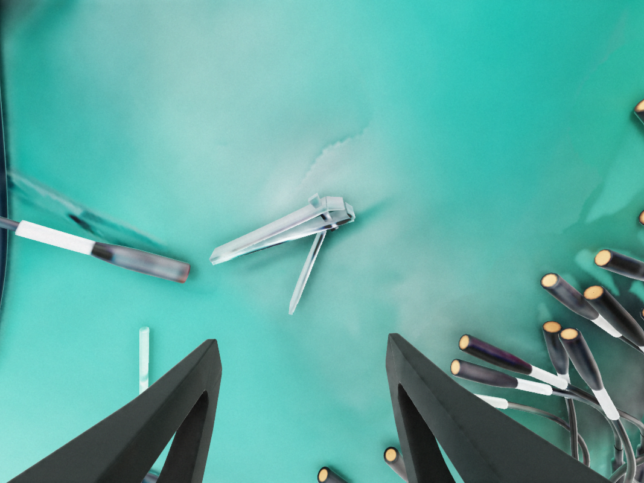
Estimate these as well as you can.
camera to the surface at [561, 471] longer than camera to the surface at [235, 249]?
nope
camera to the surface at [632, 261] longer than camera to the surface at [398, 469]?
nope
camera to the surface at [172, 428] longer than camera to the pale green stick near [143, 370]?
nope
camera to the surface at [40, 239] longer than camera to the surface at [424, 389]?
yep
